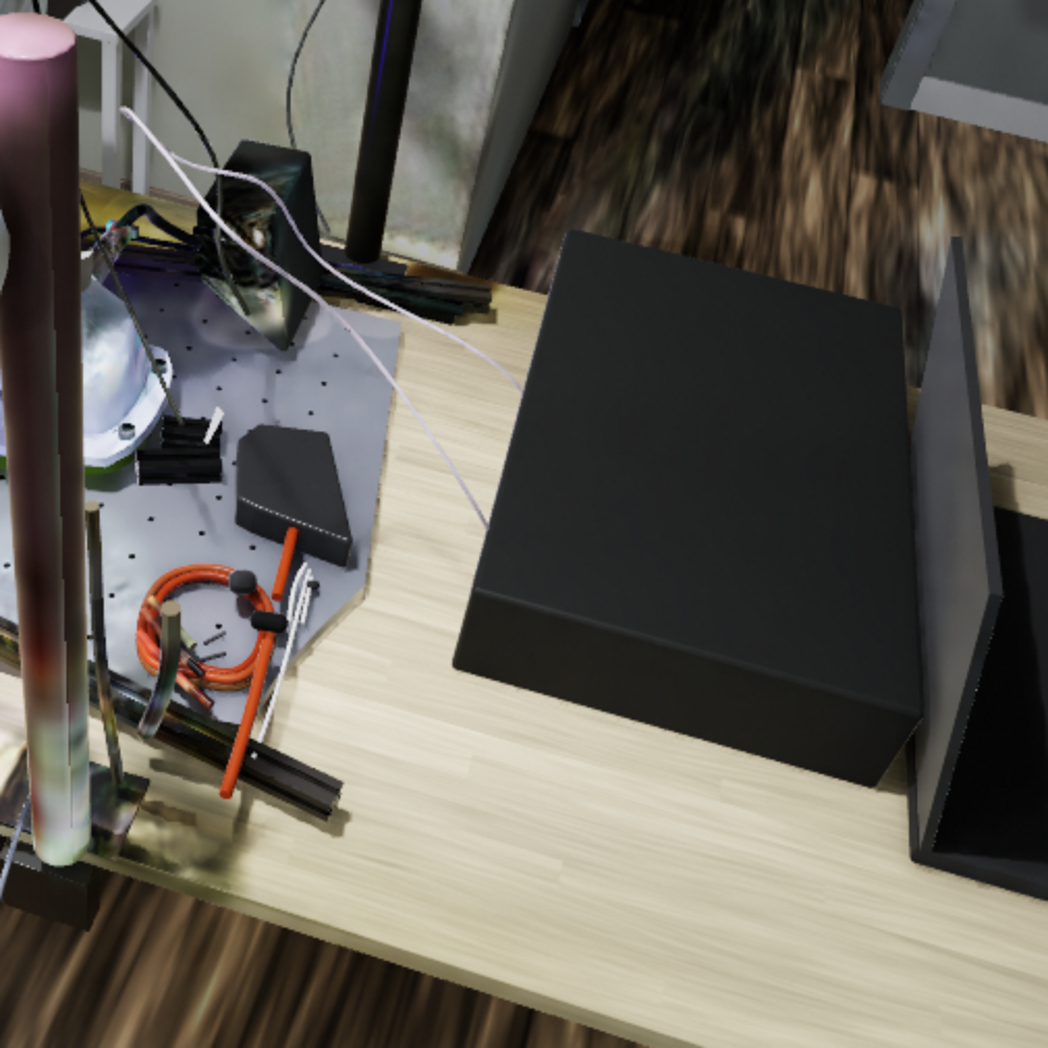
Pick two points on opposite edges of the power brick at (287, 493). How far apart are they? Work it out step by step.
True size ≈ 8.2 cm
Edges: (234, 487), (344, 501)
Apparent size = √((344 - 234)² + (501 - 487)²) = 111 px
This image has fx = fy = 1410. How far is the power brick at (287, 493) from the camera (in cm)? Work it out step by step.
Depth = focal length × true size / apparent size = 1410 × 8.2 / 111 = 104.2 cm
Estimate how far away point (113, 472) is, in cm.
108.7
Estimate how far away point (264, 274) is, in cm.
114.1
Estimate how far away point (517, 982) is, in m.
0.833
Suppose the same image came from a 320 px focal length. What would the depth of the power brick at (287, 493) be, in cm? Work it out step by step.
Depth = focal length × true size / apparent size = 320 × 8.2 / 111 = 23.6 cm
